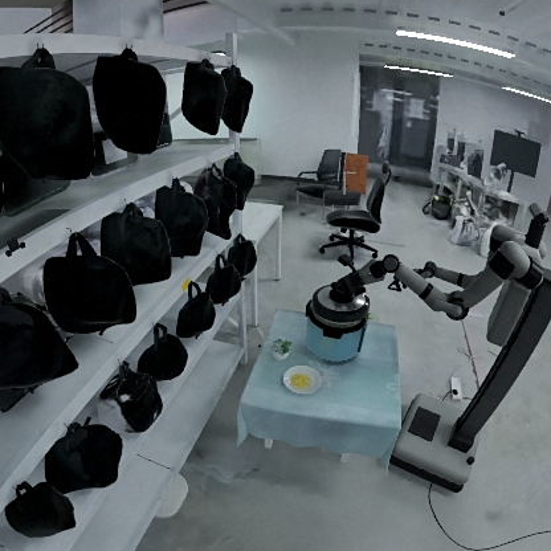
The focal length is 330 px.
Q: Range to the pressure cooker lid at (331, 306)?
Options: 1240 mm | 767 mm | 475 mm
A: 1240 mm
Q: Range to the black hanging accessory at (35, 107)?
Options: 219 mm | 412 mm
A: 412 mm
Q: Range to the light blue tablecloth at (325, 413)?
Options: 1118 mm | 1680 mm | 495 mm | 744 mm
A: 1118 mm
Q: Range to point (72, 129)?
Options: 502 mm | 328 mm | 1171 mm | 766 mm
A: 502 mm
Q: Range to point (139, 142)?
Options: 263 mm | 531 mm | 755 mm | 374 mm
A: 755 mm
